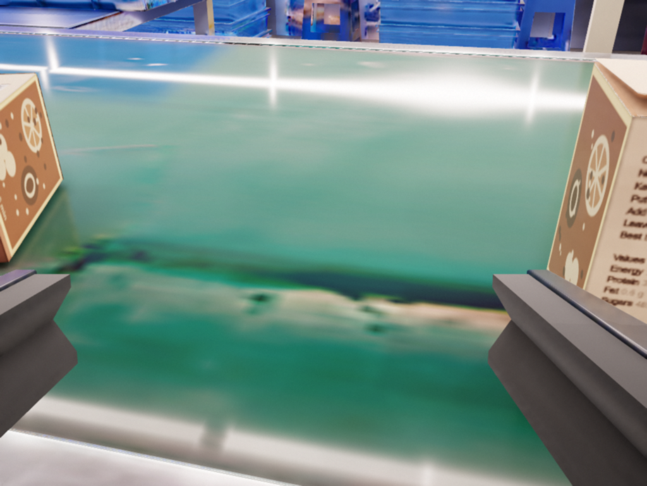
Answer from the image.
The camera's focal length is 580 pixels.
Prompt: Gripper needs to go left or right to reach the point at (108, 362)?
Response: Left.

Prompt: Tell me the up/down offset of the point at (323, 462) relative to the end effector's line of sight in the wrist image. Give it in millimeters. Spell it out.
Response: Down: sixty-eight millimetres.

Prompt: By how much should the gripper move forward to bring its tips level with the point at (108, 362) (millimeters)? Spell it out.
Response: Eighty-four millimetres.

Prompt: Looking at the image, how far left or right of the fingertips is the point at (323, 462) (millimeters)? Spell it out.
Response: Right: nine millimetres.

